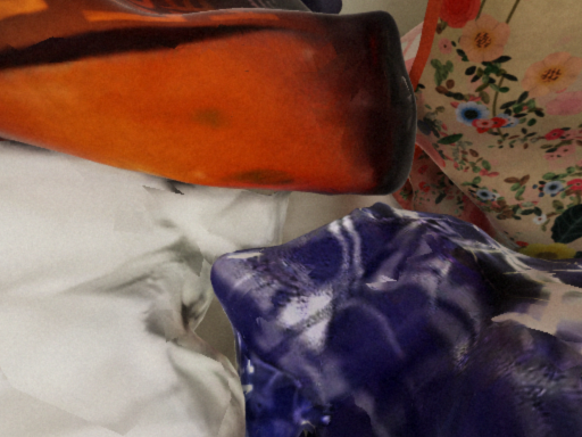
what depth is the point at x=229, y=89 at
[1] 127 millimeters [2] 89 millimeters [3] 62 millimeters
=> 1
what depth is the point at x=448, y=352 at
[1] 145 millimeters [2] 55 millimeters [3] 89 millimeters [4] 236 millimeters
=> 1
what depth is the point at x=260, y=126 at
[1] 288 millimeters [2] 140 millimeters
=> 2
